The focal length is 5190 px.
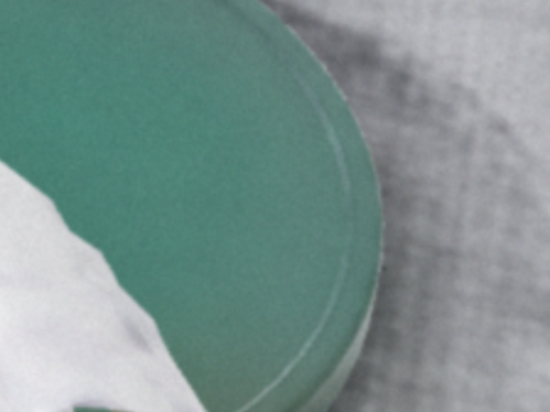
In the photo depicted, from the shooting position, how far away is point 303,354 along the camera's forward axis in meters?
0.46

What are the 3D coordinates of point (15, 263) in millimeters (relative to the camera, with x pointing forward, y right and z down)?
(382, -19, 4)

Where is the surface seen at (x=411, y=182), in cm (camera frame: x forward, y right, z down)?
(49.2, 1.3, -0.2)

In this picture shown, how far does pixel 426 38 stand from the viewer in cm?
50.8

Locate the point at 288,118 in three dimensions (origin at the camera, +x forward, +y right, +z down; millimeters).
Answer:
(484, 1, -8)

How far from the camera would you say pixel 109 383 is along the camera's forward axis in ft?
1.23

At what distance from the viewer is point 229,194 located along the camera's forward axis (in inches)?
18.71

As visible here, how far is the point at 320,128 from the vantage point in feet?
1.59

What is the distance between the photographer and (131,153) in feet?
1.57

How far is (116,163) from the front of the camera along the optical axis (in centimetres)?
47.6

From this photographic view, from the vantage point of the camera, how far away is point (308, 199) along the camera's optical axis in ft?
1.56

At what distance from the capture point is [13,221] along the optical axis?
38.7 cm

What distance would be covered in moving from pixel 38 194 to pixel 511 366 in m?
0.09
